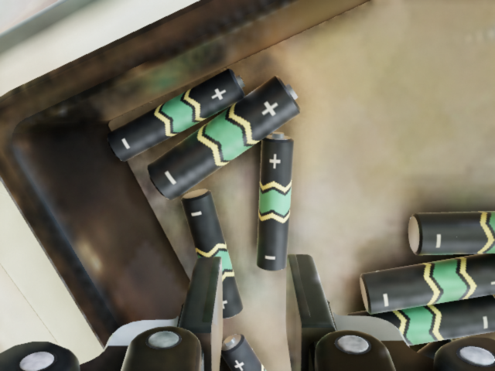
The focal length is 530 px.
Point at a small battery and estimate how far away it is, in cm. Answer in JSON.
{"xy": [270, 188], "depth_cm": 15.9}
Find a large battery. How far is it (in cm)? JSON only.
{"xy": [195, 168], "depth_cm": 15.4}
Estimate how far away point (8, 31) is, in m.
0.192
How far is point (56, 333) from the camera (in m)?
0.207
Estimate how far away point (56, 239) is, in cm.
13.1
